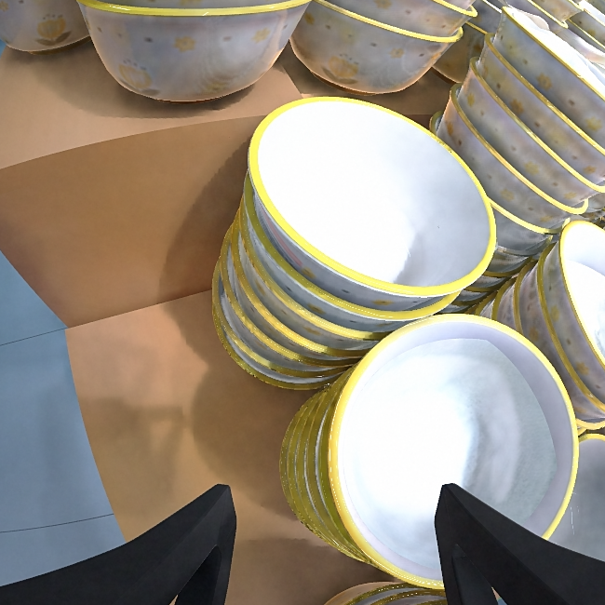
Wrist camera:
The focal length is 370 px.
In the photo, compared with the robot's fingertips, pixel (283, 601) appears lower.
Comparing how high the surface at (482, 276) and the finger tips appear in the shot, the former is higher.
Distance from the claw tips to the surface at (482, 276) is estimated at 19.4 cm.
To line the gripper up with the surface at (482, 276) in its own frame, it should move 10.0 cm right and 2.1 cm up.
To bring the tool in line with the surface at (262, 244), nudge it left.
